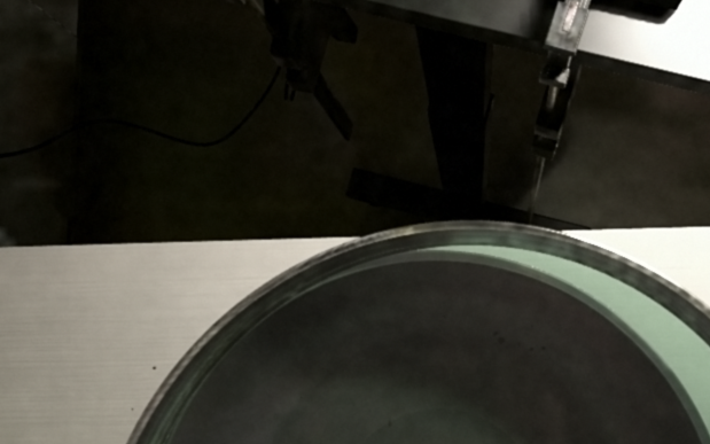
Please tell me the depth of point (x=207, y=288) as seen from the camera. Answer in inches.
Around 15 in.
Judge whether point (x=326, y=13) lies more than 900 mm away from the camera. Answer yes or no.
no
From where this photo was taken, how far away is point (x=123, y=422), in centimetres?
Approximately 38 cm.
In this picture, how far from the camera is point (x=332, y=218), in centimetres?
Somewhere near 135 cm.
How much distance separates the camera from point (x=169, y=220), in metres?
Point (x=169, y=220) sits about 1.43 m away.
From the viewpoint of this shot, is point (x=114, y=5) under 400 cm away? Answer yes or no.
yes
